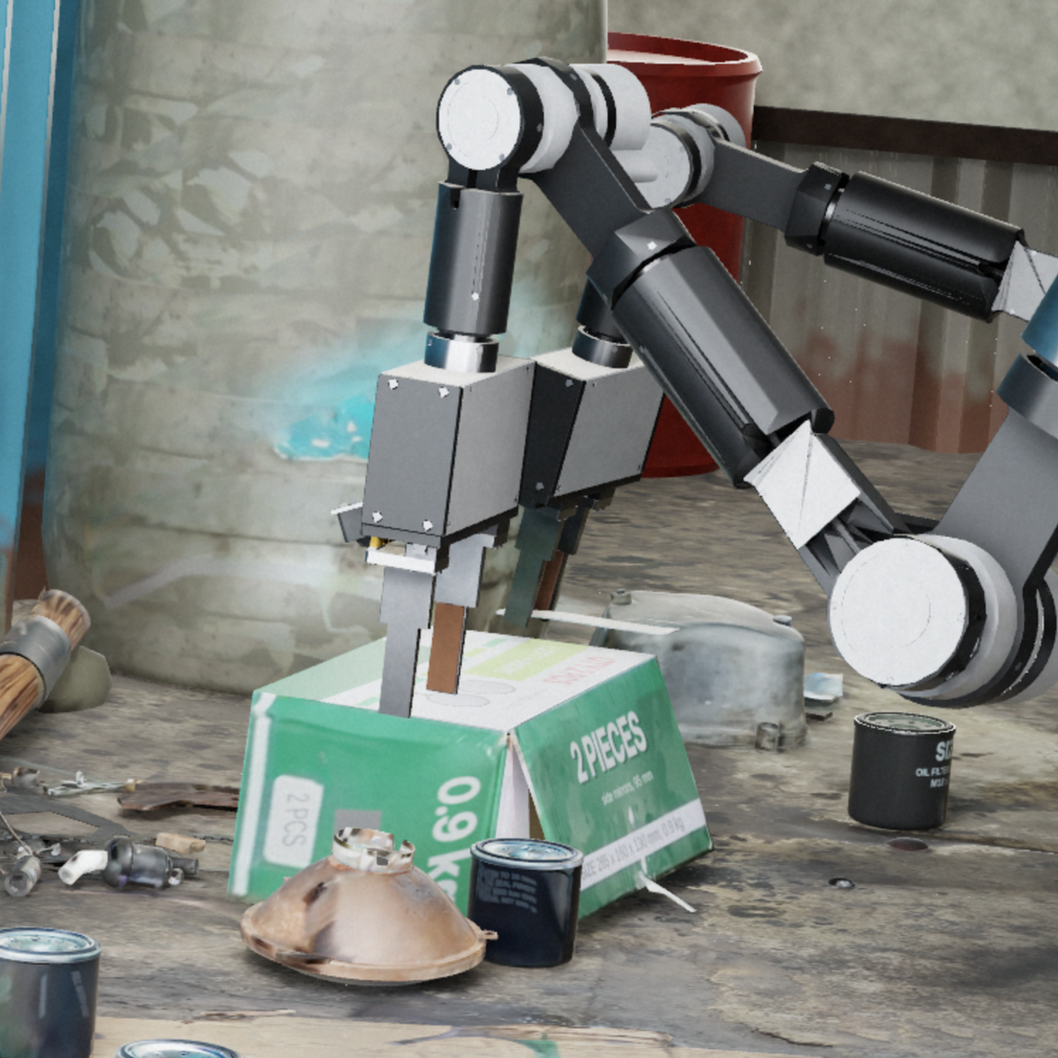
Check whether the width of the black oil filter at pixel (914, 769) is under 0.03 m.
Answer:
nope
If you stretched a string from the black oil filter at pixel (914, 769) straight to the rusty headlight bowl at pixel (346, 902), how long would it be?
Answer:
about 0.68 m
